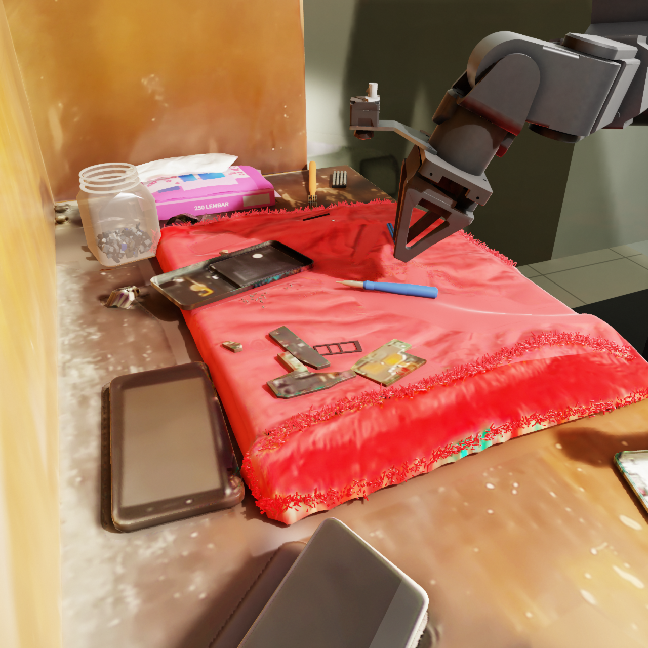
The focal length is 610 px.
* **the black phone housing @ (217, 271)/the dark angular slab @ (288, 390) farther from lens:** the black phone housing
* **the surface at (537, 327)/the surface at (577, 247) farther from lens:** the surface at (577, 247)
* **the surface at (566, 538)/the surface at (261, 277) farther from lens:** the surface at (261, 277)
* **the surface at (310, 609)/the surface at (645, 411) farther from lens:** the surface at (645, 411)
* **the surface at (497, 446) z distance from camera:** 44 centimeters
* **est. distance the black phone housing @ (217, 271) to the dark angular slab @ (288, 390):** 23 centimeters
